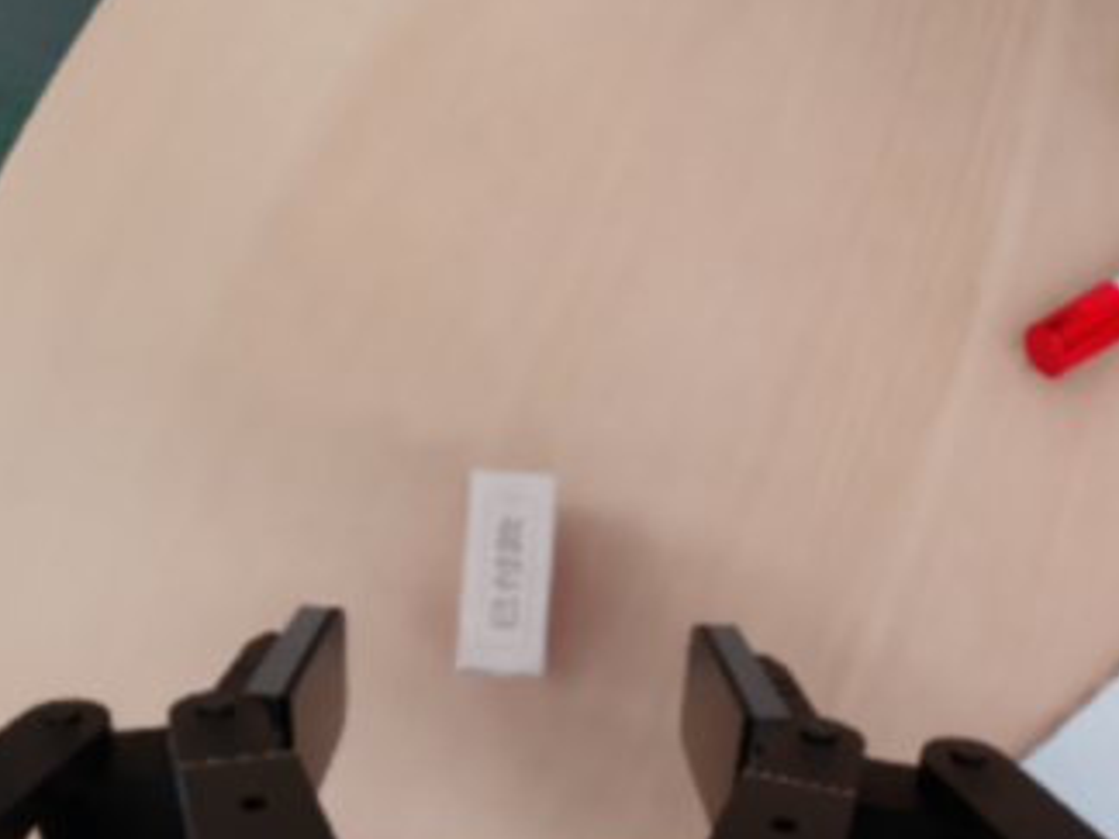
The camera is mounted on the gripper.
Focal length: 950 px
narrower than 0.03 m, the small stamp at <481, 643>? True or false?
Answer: true
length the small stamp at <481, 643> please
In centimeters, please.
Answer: That's around 3.4 cm.
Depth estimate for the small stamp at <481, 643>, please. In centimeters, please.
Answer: That's 15.6 cm.
